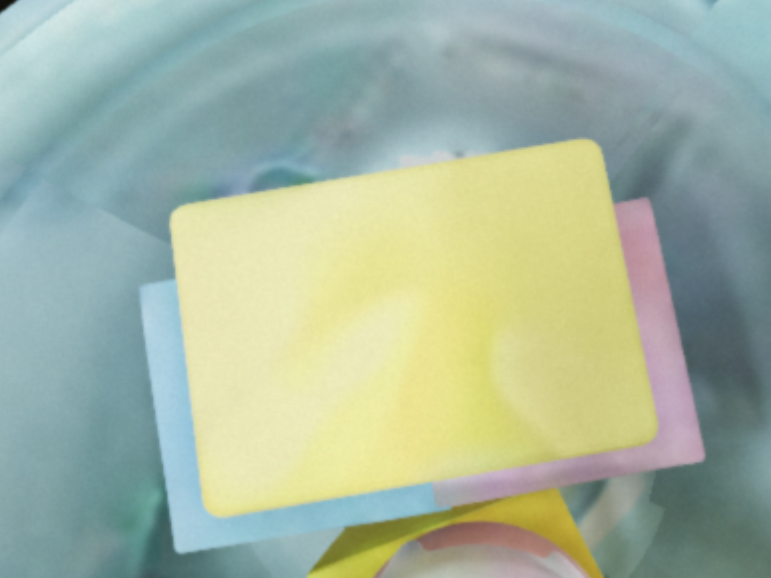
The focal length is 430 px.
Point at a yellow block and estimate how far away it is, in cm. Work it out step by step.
Location: (399, 289)
Endpoints: (187, 364), (629, 288)
Size in the image = √((629 − 187)² + (364 − 288)²) = 448 px
Real size ≈ 10.1 cm
Distance = focal length × real size ÷ size in the image = 430 × 10.1 ÷ 448 = 9.7 cm
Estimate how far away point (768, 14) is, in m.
0.091
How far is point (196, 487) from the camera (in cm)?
10.7
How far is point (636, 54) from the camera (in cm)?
11.0
